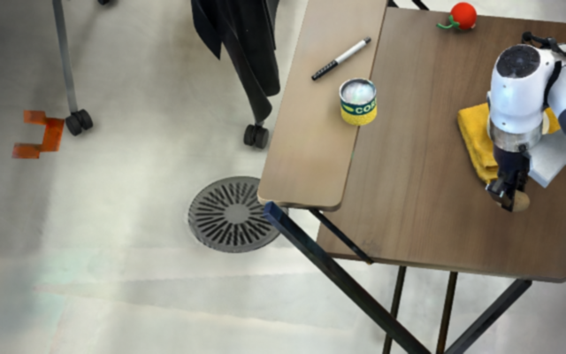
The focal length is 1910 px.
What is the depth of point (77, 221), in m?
4.400
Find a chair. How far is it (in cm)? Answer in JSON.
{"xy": [261, 22], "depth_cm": 426.8}
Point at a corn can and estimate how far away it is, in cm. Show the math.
Pixel: (363, 94)
Endpoints: (357, 77), (357, 125)
Apparent size = 125 - 77 = 48 px
Actual size ≈ 8.5 cm
Distance from the camera = focal length · actual size / apparent size = 1910 · 8.5 / 48 = 338.2 cm
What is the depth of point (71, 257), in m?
4.331
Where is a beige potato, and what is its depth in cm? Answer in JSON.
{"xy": [523, 203], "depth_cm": 331.5}
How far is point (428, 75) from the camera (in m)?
3.649
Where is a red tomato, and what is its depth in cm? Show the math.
Pixel: (465, 12)
Endpoints: (456, 28), (457, 3)
Apparent size = √((457 - 456)² + (28 - 3)²) = 25 px
Actual size ≈ 4.8 cm
Distance from the camera = focal length · actual size / apparent size = 1910 · 4.8 / 25 = 366.7 cm
